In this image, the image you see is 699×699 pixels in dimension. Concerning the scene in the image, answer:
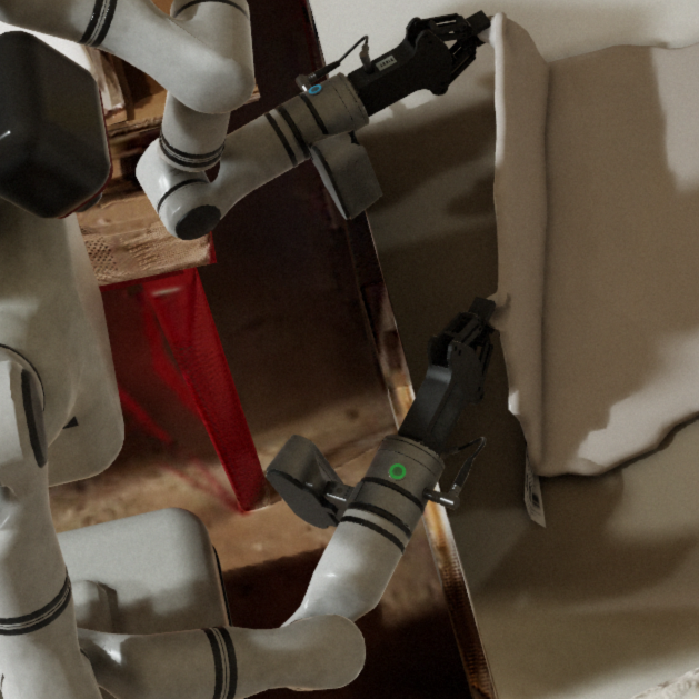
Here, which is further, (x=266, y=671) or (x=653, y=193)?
(x=653, y=193)

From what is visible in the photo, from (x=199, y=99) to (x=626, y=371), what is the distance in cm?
44.6

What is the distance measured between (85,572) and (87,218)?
0.514m

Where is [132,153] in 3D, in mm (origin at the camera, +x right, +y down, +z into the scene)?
(-228, -206, 1981)

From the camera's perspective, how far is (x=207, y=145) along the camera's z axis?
166.6cm

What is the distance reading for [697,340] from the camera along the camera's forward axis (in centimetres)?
167.4

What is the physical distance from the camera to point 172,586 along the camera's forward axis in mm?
2243

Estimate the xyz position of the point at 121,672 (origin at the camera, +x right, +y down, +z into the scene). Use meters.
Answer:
(-0.170, 0.241, 1.413)

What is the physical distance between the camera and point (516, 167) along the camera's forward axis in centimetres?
167.7

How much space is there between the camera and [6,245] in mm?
1392

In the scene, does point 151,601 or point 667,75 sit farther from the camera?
point 151,601

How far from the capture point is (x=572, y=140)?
1.807 metres

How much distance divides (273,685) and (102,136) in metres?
0.434

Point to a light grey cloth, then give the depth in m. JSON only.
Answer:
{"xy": [627, 320], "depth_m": 1.691}

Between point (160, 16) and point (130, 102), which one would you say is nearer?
point (160, 16)

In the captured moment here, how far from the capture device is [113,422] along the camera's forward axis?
1536mm

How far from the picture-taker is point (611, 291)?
1709 mm

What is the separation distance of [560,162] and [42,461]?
0.734 meters
